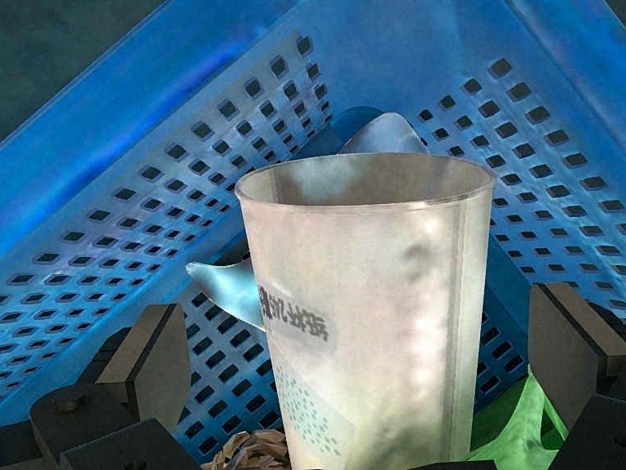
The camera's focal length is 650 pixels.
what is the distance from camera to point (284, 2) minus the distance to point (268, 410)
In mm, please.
-111
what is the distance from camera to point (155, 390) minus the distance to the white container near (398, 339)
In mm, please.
-38
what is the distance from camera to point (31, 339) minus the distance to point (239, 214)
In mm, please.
-33
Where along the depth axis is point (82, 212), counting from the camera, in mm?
145
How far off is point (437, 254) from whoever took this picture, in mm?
155
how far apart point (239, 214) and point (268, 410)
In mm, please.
73
